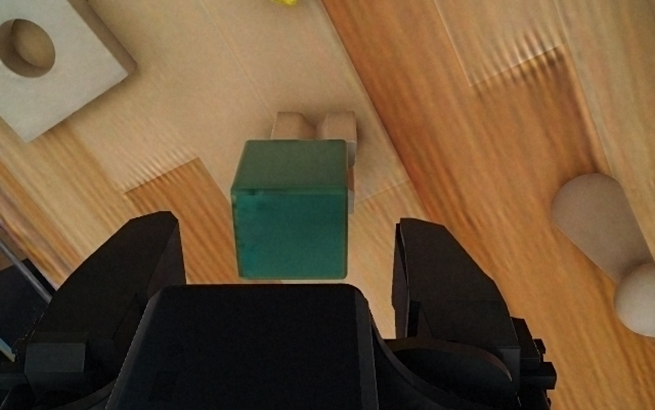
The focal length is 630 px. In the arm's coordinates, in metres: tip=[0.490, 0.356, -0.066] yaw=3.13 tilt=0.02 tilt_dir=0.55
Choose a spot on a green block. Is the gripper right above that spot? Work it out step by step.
Green block: pixel (292, 224)
Where the gripper would land: (291, 241)
Offset right in the picture ≈ 0.001 m
Offset up in the picture ≈ 0.005 m
Picture right, in the arm's axes = (cos(yaw), sin(yaw)) = (cos(3.13), sin(3.13)) = (-1.000, 0.012)
Picture up, in the arm's axes = (-sin(yaw), cos(yaw)) = (-0.012, -1.000)
Move = offset right × picture right + offset up × picture up = 0.001 × (-1.000, 0.012) + 0.005 × (-0.012, -1.000) = (-0.001, -0.005) m
New position = tip + move = (0.490, 0.356) + (-0.001, -0.005) = (0.489, 0.351) m
Distance to move = √((-0.001)² + (-0.005)²) = 0.005 m
Lined up (within 0.02 m)? 0.005 < 0.02, so yes
